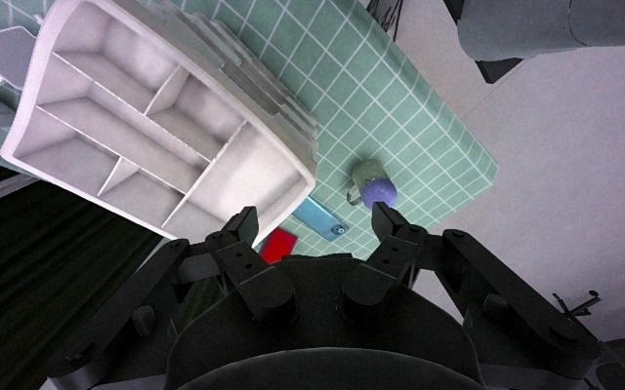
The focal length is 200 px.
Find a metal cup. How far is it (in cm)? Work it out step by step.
Location: (371, 166)
Opposite edges: (349, 189), (383, 166)
Size in the image = √((383 − 349)² + (189 − 166)²) = 41 px
Physical size ≈ 8.6 cm
Distance = focal length × physical size ÷ size in the image = 200 × 8.6 ÷ 41 = 42.0 cm
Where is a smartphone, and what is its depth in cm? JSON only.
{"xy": [331, 226], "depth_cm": 52.6}
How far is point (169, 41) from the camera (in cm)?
14.6
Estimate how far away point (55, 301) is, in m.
0.527
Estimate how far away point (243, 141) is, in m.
0.207
